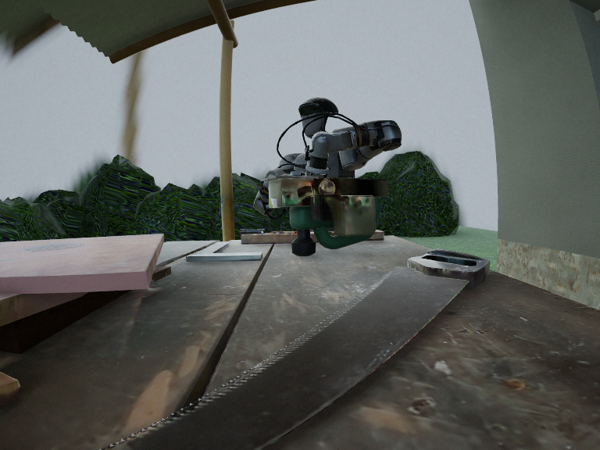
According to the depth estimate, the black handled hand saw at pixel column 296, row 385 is 15.9 centimeters from the camera.
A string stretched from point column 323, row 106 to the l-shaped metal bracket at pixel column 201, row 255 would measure 65.1 centimeters.
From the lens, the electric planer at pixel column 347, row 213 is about 59.3 centimeters away.
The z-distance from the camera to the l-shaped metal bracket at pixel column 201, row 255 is 60.7 centimeters.
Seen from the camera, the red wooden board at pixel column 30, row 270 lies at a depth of 18.5 centimeters.
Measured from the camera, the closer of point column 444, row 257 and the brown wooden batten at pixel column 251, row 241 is point column 444, row 257.
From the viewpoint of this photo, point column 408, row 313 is 25.6 centimeters away.
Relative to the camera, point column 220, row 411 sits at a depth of 13.4 centimeters.
